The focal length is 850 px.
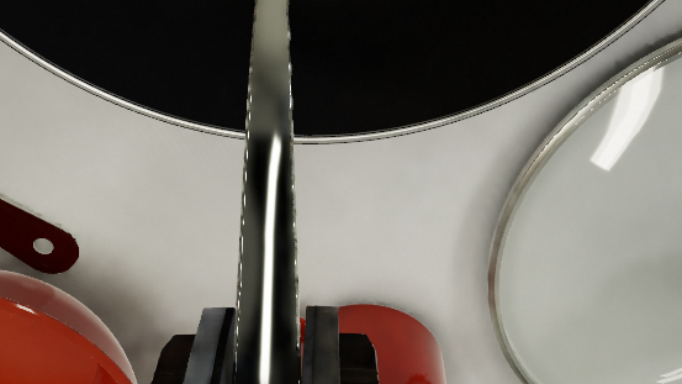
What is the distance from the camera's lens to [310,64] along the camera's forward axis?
28.2 cm

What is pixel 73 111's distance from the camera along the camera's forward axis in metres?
0.359

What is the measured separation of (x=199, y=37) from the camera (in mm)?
285

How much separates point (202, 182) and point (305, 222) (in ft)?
0.163

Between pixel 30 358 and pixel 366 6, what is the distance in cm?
25.3

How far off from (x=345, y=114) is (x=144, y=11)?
0.083 meters

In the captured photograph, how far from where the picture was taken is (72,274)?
405 mm

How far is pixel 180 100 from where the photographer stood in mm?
247

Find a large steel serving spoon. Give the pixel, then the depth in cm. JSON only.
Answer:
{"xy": [6, 215], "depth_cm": 38.3}

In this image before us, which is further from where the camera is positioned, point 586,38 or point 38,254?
point 38,254

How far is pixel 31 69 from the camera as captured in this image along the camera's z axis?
0.349 metres

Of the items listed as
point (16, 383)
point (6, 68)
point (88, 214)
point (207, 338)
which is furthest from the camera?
point (16, 383)

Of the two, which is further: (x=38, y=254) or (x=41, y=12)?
(x=38, y=254)

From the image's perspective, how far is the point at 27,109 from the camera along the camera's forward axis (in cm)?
35.8

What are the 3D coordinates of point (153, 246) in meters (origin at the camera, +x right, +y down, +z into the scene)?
(-0.087, 0.025, 0.395)

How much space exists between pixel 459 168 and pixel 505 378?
12.9 cm

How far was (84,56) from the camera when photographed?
242 millimetres

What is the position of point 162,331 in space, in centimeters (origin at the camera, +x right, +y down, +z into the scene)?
(-8.9, 7.0, 42.3)
